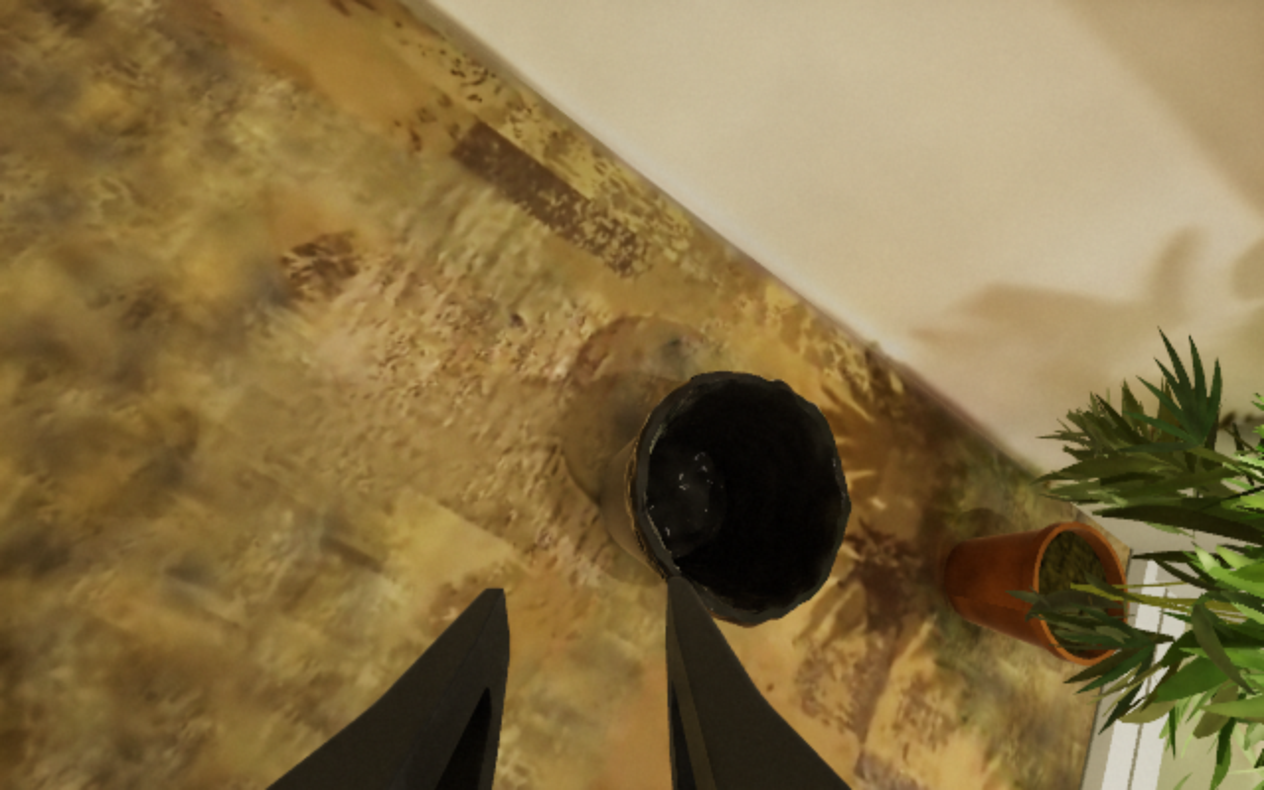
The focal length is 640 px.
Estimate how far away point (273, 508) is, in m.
0.760
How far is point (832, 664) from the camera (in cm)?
100.3
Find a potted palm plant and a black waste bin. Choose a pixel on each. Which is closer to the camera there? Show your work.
Potted palm plant: at (1055, 571), depth ~ 97.0 cm
Black waste bin: at (747, 522), depth ~ 87.4 cm
Comparison: 87.4 < 97.0
Closer: black waste bin
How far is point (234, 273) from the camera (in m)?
0.788
